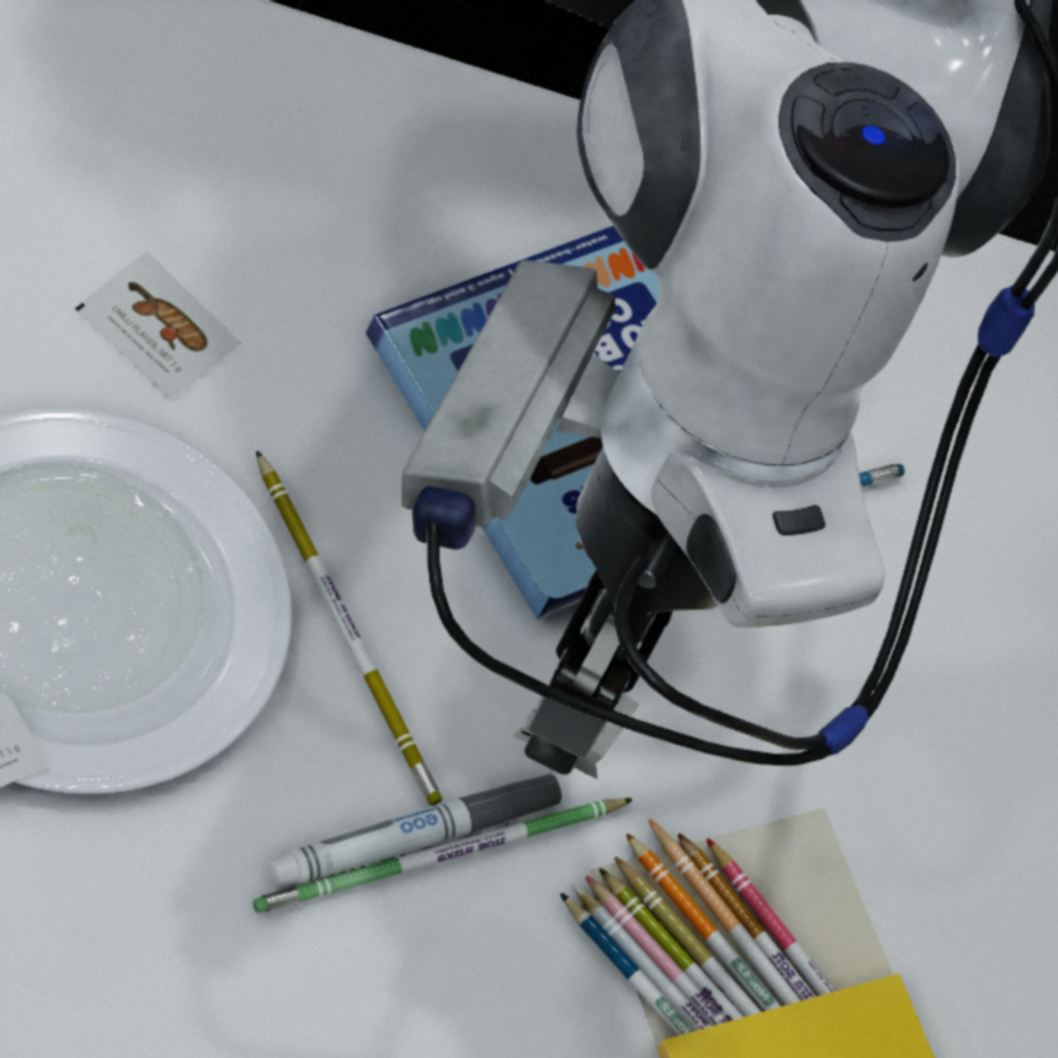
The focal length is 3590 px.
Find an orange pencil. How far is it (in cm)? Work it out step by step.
Pixel: (757, 993)
Edge pixels: (626, 833), (772, 1008)
Size in the image = √((772 - 626)² + (1008 - 833)²) = 228 px
True size ≈ 10.1 cm
Distance = focal length · true size / size in the image = 3590 · 10.1 / 228 = 159.0 cm
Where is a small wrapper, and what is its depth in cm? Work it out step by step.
Pixel: (133, 313)
Edge pixels: (110, 279), (205, 371)
Size in the image = √((205 - 110)² + (371 - 279)²) = 132 px
True size ≈ 6.3 cm
Distance = focal length · true size / size in the image = 3590 · 6.3 / 132 = 171.3 cm
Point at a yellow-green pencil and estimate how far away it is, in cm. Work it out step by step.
Pixel: (648, 920)
Edge pixels: (600, 868), (736, 1019)
Size in the image = √((736 - 600)² + (1019 - 868)²) = 203 px
True size ≈ 9.0 cm
Distance = focal length · true size / size in the image = 3590 · 9.0 / 203 = 159.2 cm
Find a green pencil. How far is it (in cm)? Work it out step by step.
Pixel: (555, 820)
Edge pixels: (253, 906), (631, 798)
Size in the image = √((631 - 253)² + (906 - 798)²) = 393 px
True size ≈ 18.2 cm
Distance = focal length · true size / size in the image = 3590 · 18.2 / 393 = 166.3 cm
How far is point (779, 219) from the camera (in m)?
1.255
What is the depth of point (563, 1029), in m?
1.560
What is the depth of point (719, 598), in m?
1.333
